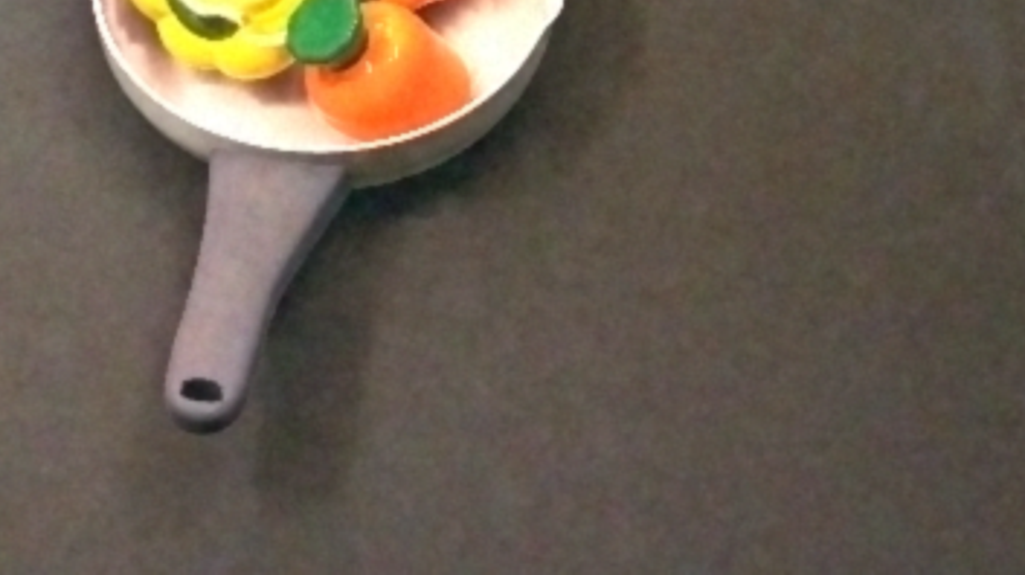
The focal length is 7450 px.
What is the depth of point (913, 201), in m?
1.863
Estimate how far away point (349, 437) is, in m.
1.821
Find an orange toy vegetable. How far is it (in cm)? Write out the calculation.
Location: (405, 79)
Opposite edges: (308, 90), (430, 29)
Size in pixels = √((430 − 308)² + (90 − 29)²) = 136 px
Real size ≈ 3.4 cm
Depth = focal length × real size / size in pixels = 7450 × 3.4 / 136 = 186.2 cm
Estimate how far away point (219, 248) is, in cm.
181.4
